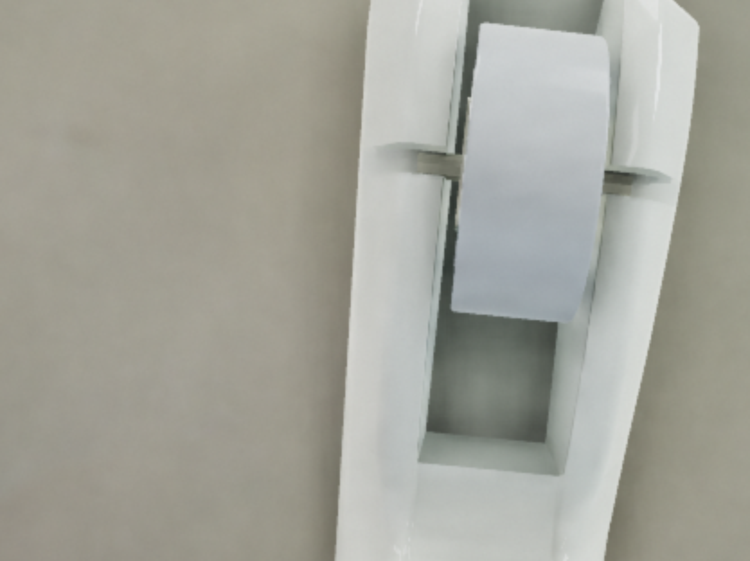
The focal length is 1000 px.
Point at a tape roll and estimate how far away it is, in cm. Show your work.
Position in the image: (544, 160)
Endpoints: (518, 318), (548, 30)
Span in pixels = sqrt((548 - 518)^2 + (318 - 30)^2) = 290 px
Actual span: about 4.1 cm
Depth = focal length * actual span / span in pixels = 1000 * 4.1 / 290 = 14.1 cm
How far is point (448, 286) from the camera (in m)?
0.182
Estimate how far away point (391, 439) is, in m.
0.155
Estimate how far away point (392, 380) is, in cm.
15.1
